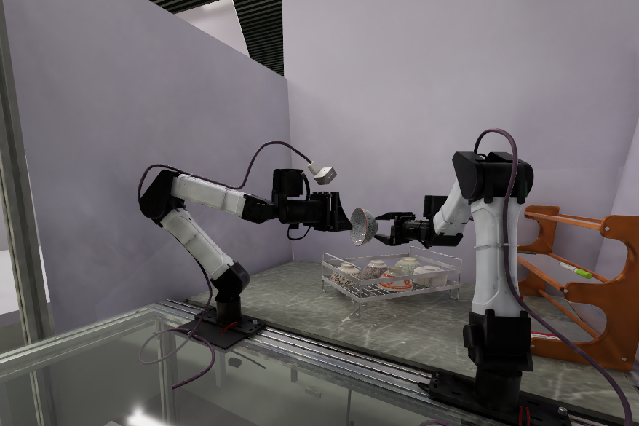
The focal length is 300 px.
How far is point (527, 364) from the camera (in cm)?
47.7
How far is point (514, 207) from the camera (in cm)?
49.5
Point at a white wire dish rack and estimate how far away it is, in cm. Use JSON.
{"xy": [325, 263], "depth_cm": 105.3}
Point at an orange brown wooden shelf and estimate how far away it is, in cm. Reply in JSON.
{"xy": [628, 313], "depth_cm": 60.6}
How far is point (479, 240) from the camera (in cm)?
52.7
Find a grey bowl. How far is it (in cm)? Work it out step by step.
Pixel: (364, 226)
Endpoints: (363, 209), (363, 244)
Size in the image = 244 - 209 = 35 px
Real size ≈ 10.3 cm
Distance from the camera = focal length × real size / size in the image = 300 × 10.3 / 35 = 88.3 cm
